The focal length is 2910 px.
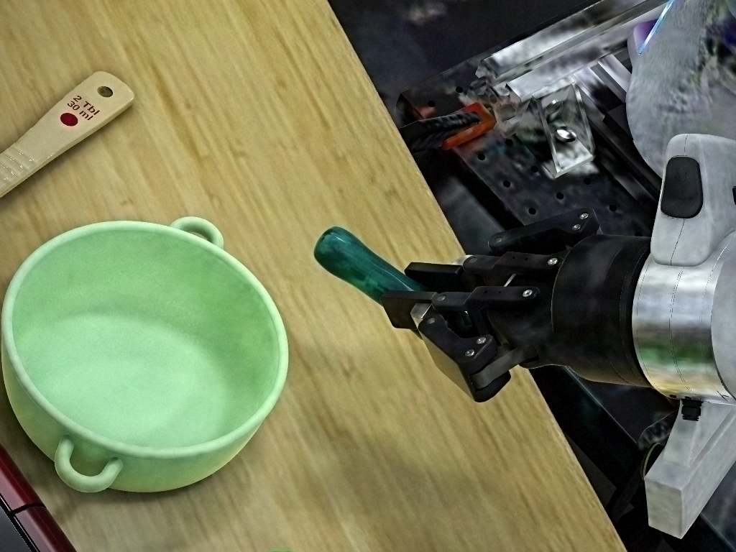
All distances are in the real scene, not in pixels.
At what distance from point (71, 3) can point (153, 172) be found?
0.13 metres

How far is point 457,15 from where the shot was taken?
76.74 inches

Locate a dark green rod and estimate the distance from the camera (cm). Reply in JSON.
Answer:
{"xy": [348, 257], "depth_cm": 156.0}

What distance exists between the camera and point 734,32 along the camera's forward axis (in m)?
1.75

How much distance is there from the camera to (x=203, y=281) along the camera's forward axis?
5.296 feet

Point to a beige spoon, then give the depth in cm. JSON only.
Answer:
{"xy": [84, 120], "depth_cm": 168.9}

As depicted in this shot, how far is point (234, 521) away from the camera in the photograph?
155.8 cm

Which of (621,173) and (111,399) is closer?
(111,399)

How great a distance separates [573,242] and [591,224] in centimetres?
1.4

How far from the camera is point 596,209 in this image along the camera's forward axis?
185.6 cm

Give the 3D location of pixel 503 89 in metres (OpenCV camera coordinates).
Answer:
(0.087, -0.119, 1.858)

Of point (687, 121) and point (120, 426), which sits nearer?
point (120, 426)

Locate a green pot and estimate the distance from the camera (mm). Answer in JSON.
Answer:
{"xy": [92, 374], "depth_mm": 1590}

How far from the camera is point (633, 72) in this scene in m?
1.87

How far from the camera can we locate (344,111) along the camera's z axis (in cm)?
176.1

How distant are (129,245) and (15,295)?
86mm

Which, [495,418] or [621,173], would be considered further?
[621,173]

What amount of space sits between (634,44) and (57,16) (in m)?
0.38

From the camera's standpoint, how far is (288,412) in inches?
63.45

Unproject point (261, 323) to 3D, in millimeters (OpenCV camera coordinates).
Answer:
(-58, 26, 1594)
